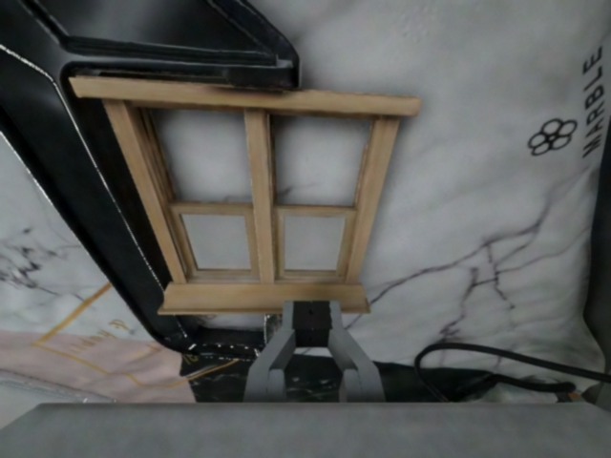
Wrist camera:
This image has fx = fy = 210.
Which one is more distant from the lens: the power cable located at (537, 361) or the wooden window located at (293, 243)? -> the power cable
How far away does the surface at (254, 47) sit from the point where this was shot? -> approx. 82 mm
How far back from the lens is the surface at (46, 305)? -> approx. 199 mm
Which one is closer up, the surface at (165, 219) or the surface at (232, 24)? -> the surface at (232, 24)
